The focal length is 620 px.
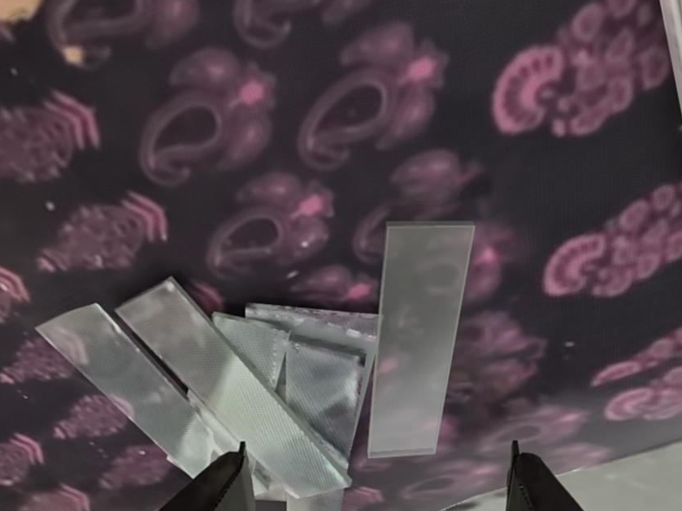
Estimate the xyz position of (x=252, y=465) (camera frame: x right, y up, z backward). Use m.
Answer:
(-0.034, -0.082, -0.243)

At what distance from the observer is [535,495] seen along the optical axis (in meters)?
0.081

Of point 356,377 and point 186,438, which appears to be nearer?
point 356,377

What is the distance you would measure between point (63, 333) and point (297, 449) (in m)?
0.092

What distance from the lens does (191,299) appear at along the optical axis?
0.675ft

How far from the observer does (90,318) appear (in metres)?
0.221

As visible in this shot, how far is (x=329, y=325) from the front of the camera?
0.686ft

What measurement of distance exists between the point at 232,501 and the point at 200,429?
15.7 centimetres

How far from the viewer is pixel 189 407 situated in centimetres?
23.5

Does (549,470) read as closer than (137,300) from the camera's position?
Yes

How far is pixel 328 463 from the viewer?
226 mm

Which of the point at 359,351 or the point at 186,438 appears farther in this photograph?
the point at 186,438

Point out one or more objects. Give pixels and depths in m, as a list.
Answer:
- clear glass strip [414,358]: 0.212 m

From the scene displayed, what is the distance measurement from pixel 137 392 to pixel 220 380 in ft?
0.126

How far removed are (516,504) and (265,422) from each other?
0.149 m

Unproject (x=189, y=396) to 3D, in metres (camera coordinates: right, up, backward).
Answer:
(-0.055, -0.052, -0.232)

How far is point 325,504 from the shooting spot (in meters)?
0.254

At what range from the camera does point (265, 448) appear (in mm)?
231
